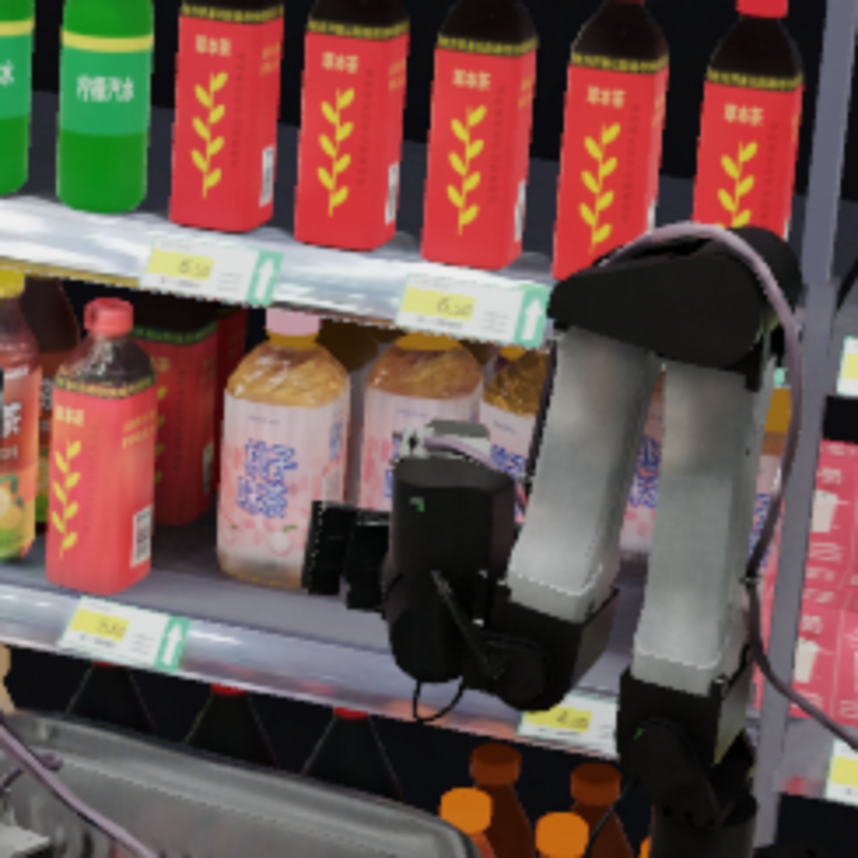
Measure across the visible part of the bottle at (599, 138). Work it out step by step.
True size ≈ 6.9 cm
Edge pixels: (564, 136), (661, 144)
Apparent size = √((661 − 564)² + (144 − 136)²) = 97 px
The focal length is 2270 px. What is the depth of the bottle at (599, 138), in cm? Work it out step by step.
Distance = focal length × true size ÷ apparent size = 2270 × 6.9 ÷ 97 = 161.5 cm
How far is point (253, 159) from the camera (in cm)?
166.3
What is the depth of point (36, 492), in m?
1.808
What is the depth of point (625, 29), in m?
1.580
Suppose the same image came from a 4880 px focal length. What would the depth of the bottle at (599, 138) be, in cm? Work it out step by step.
Distance = focal length × true size ÷ apparent size = 4880 × 6.9 ÷ 97 = 347.1 cm
